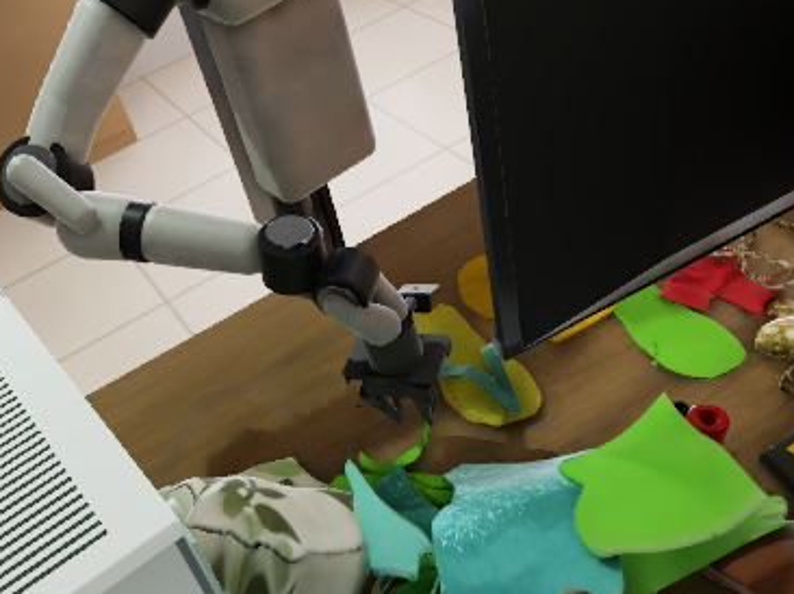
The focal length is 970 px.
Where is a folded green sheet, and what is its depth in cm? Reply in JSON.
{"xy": [630, 497], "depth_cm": 85.9}
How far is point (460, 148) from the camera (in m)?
2.88
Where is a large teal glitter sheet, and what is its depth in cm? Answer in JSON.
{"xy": [487, 551], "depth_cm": 86.2}
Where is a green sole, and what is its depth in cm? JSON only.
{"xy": [649, 321], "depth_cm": 112.6}
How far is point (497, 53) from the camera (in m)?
0.52
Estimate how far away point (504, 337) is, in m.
0.64
